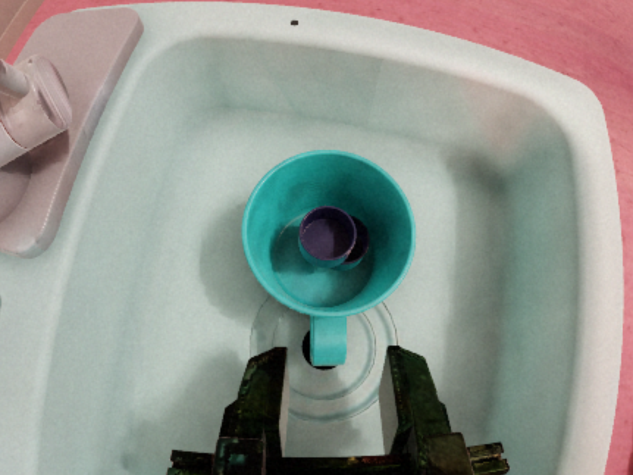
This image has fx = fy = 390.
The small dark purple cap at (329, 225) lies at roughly 16.4 cm from the camera.
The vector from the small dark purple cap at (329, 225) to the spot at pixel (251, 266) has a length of 4.5 cm.
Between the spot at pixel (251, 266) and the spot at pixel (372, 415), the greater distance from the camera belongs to the spot at pixel (372, 415).
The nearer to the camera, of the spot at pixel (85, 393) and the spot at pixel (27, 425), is the spot at pixel (27, 425).
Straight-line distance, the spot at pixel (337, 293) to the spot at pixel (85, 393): 11.6 cm.
